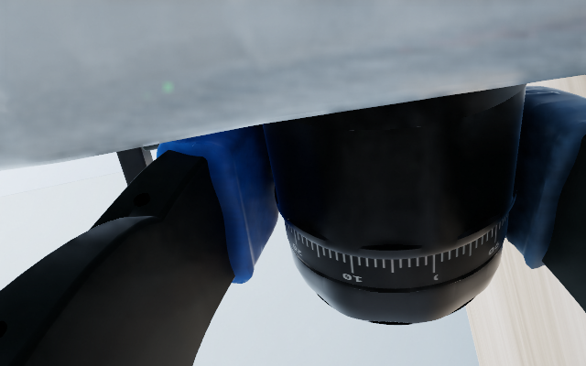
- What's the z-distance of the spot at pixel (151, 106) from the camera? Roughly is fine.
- 5 cm
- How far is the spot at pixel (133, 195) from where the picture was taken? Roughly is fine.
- 8 cm
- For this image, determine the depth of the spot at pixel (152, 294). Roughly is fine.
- 7 cm
